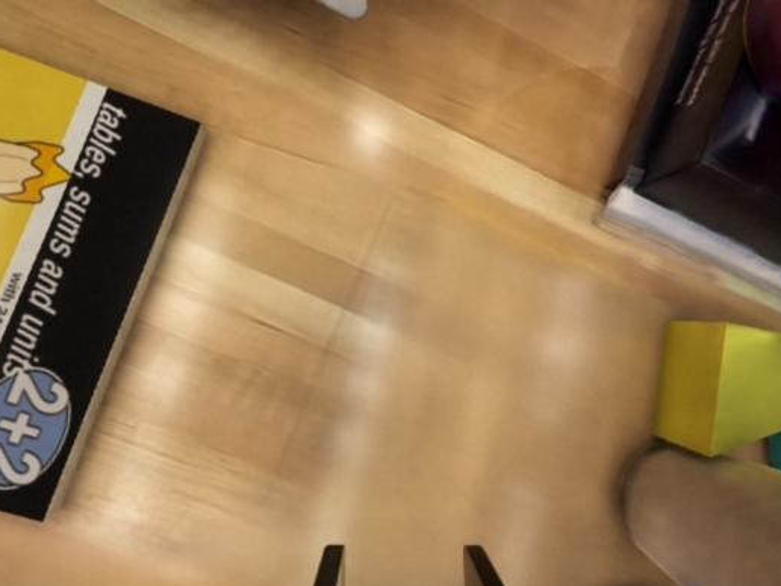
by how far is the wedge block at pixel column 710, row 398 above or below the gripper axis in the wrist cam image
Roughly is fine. Approximately 5 cm up.
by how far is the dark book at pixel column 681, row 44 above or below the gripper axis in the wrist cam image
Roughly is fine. Approximately 27 cm up.
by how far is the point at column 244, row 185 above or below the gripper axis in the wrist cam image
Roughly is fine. Approximately 17 cm up.
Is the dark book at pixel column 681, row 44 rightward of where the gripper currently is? yes
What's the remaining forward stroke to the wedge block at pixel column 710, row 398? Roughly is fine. Still 6 cm.
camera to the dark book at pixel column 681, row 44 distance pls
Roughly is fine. The dark book at pixel column 681, row 44 sits about 20 cm away.
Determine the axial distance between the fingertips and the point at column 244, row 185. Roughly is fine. 5 cm ahead.
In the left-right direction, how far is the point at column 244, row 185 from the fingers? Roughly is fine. It comes to 9 cm to the left.
